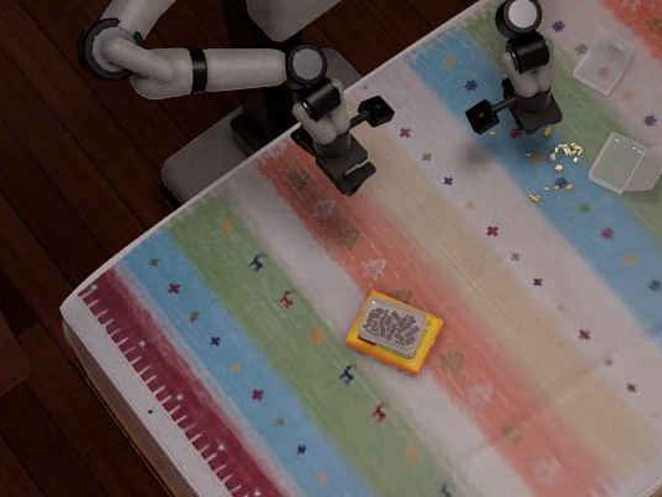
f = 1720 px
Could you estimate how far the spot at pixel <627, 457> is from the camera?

2.67 meters or so.

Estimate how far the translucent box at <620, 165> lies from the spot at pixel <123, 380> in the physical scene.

0.90 meters

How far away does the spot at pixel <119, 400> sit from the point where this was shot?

The spot at pixel <119, 400> sits about 2.75 meters away.

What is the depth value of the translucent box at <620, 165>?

The translucent box at <620, 165> sits about 2.88 meters away.

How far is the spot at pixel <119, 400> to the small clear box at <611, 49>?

Roughly 1.03 meters.

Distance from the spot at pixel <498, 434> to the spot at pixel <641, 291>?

It's about 0.34 meters.

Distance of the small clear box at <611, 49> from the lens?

Depth: 2.94 meters.

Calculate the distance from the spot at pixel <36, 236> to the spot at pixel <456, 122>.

roughly 1.18 meters

